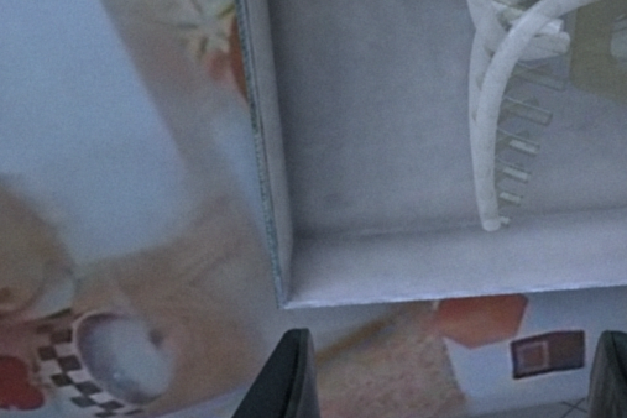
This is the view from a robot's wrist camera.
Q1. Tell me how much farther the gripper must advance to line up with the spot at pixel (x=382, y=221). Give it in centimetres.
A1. Roughly 10.0 cm.

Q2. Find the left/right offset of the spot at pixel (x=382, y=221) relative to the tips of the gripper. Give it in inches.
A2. 0.5 in left.

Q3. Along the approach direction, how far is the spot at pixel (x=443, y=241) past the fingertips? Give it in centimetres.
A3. Roughly 9.6 cm.

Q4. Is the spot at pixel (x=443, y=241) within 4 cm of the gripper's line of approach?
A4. Nope.

